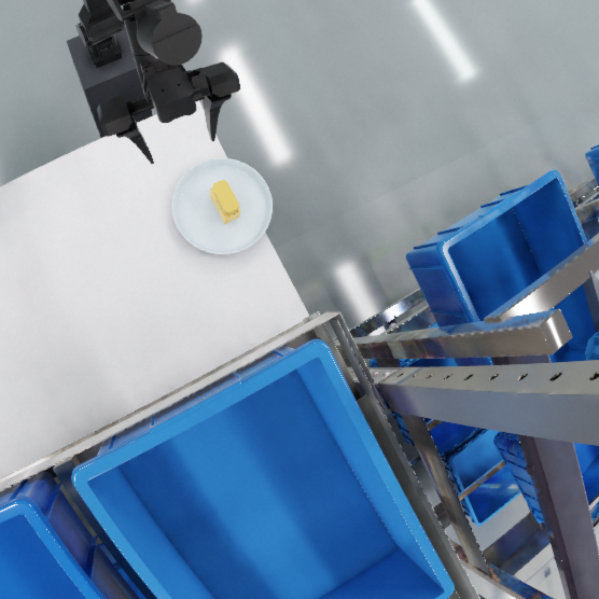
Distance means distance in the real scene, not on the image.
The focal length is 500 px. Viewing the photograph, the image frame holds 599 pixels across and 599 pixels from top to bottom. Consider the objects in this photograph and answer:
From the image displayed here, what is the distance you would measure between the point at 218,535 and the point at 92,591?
247 millimetres

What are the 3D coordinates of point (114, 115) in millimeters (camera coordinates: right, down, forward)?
(-231, -219, 560)

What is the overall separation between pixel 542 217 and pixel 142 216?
0.84 meters

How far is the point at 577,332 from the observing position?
1092mm

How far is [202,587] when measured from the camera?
72.1 cm

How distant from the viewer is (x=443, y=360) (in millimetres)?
1508

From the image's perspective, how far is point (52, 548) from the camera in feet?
1.72

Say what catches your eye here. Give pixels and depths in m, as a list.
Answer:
- blue plate (190, 199): 0.898 m

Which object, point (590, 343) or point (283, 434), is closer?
point (590, 343)

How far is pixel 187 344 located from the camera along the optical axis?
2.856 ft

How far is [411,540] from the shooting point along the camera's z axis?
2.247 feet

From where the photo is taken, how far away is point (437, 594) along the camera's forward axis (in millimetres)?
674

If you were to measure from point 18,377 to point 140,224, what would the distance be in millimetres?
360

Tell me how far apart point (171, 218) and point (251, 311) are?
0.737 feet

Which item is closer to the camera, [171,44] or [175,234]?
[171,44]

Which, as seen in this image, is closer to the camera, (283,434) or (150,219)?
(283,434)

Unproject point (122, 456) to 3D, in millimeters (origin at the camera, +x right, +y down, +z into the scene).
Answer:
(-208, 186, 550)

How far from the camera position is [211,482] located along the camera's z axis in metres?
0.74
